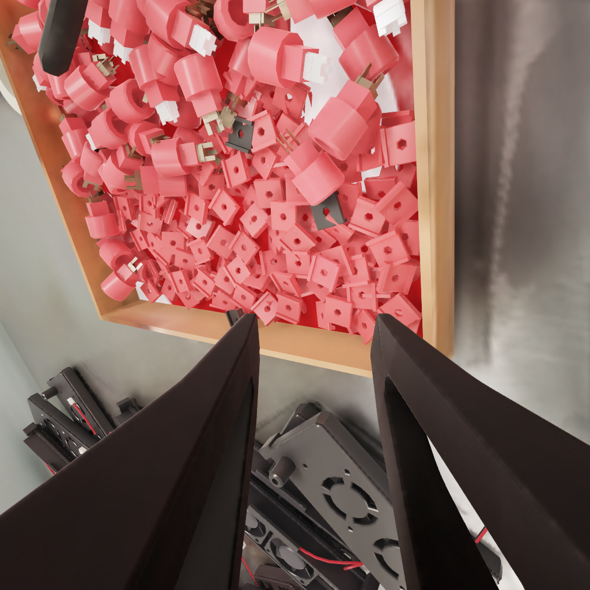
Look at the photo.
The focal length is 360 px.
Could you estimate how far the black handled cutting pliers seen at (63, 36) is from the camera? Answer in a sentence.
Measured from the camera, the black handled cutting pliers seen at (63, 36) is 13.6 cm away.
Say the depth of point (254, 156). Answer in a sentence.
From the look of it, point (254, 156) is 17.3 cm from the camera.
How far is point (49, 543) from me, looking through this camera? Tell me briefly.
Point (49, 543) lies at roughly 2.9 cm from the camera.
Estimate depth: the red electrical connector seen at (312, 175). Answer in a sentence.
The depth of the red electrical connector seen at (312, 175) is 13.8 cm.
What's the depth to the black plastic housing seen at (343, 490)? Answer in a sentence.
Measured from the camera, the black plastic housing seen at (343, 490) is 20.0 cm away.
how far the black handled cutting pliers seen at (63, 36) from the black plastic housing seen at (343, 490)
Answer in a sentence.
The black handled cutting pliers seen at (63, 36) and the black plastic housing seen at (343, 490) are 24.3 cm apart.
